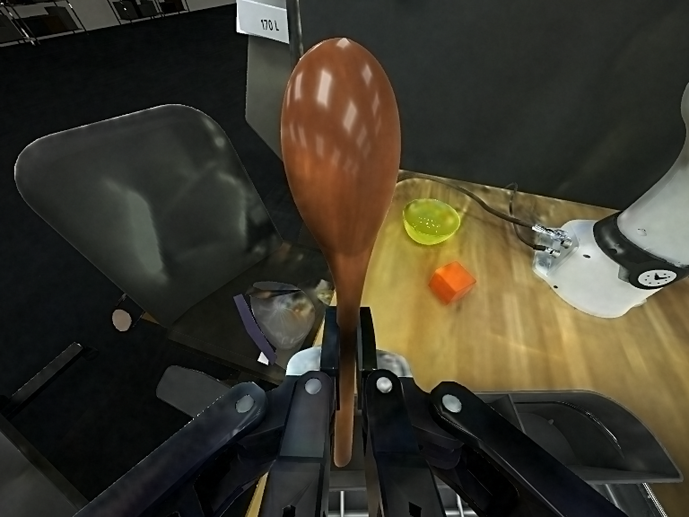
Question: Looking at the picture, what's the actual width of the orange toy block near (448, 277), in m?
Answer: about 0.068 metres

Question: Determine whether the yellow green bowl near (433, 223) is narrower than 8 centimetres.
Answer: no

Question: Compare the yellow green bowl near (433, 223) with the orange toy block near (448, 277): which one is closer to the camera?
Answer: the orange toy block

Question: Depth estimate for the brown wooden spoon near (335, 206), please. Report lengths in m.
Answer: about 0.070 metres

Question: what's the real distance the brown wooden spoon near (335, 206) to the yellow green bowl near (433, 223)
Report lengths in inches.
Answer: about 21.2 inches

